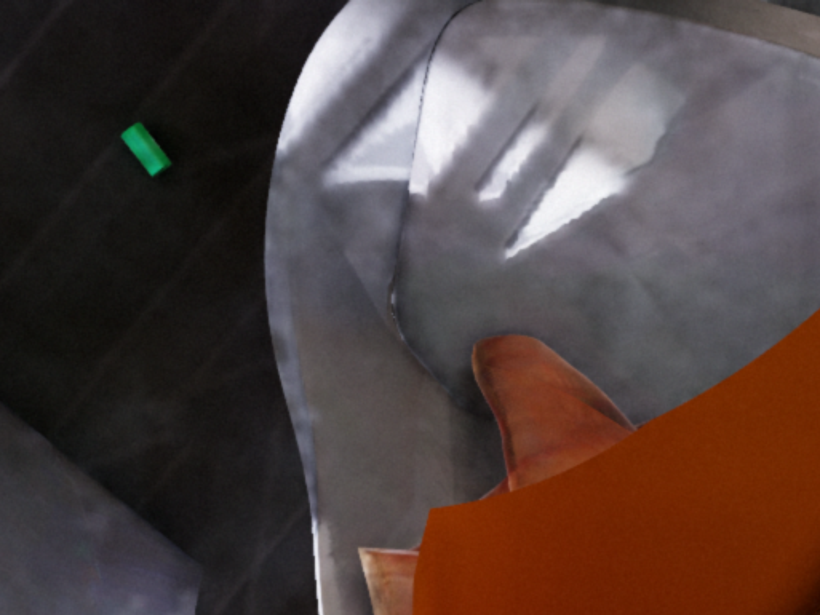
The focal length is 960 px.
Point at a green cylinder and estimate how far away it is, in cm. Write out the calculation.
Pixel: (154, 155)
Endpoints: (129, 128), (162, 170)
Span in pixels = √((162 - 129)² + (170 - 128)²) = 53 px
Real span ≈ 6.2 cm
Depth = focal length · real span / span in pixels = 960 · 6.2 / 53 = 112.3 cm
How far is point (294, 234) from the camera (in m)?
0.822
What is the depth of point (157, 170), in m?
1.151
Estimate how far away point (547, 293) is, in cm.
91.8
